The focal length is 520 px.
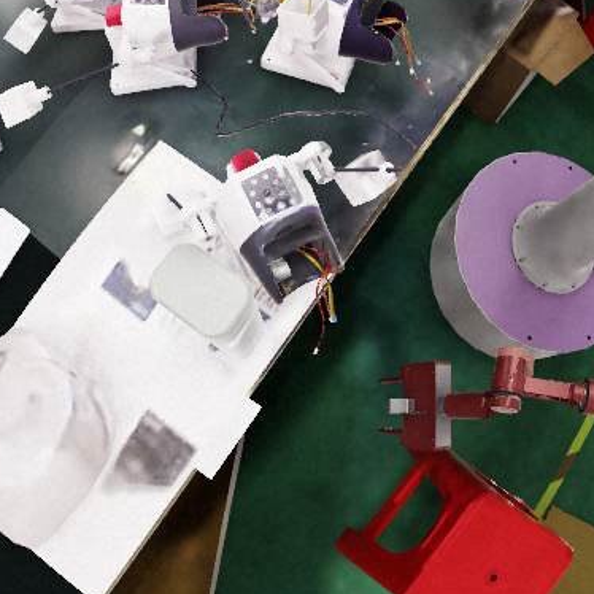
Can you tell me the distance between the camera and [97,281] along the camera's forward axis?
29.73 inches

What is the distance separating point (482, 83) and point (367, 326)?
868 millimetres

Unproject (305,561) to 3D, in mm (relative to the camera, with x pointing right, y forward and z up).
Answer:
(16, 1374, -767)

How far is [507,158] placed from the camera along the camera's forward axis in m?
1.286

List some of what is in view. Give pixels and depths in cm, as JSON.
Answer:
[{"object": "grey canister", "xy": [207, 305], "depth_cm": 49.6}]

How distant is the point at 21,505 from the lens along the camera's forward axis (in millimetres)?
641

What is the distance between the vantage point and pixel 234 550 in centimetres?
137.9

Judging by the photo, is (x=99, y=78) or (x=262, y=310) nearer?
(x=262, y=310)

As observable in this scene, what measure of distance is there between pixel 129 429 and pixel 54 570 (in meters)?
0.269

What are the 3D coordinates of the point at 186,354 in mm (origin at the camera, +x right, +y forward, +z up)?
(-159, 735, -84)

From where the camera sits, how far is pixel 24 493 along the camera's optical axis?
640 millimetres

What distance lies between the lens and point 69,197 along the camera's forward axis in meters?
0.783

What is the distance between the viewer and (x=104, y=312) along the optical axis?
74.6cm

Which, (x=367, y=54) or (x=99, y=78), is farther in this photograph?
(x=99, y=78)

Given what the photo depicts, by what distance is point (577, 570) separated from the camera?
1.340 meters

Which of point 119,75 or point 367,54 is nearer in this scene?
point 367,54

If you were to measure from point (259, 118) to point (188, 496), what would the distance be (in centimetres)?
93.9

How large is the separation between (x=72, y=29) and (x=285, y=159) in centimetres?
59.9
